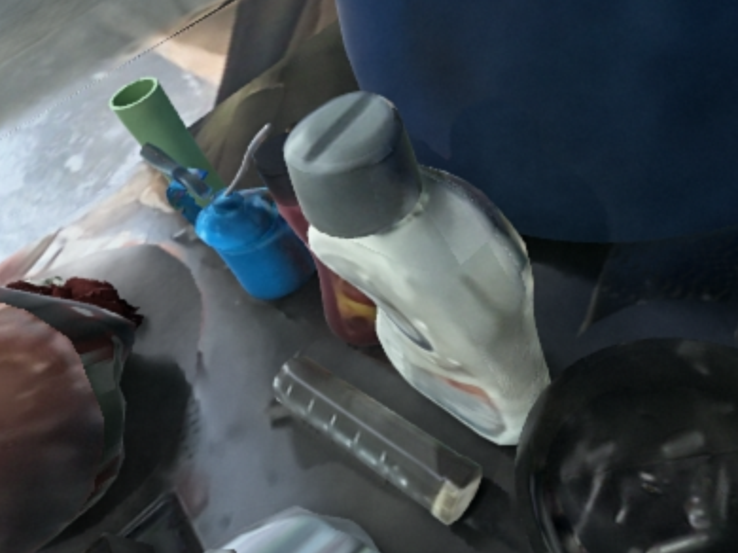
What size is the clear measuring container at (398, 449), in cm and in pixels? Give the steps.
Physical size ≈ 16.0 cm
Edge pixels: (278, 371), (471, 500)
Apparent size = √((471 − 278)² + (500 − 371)²) = 232 px
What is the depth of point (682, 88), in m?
0.25
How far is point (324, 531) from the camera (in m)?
0.29
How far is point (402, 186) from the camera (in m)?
0.16
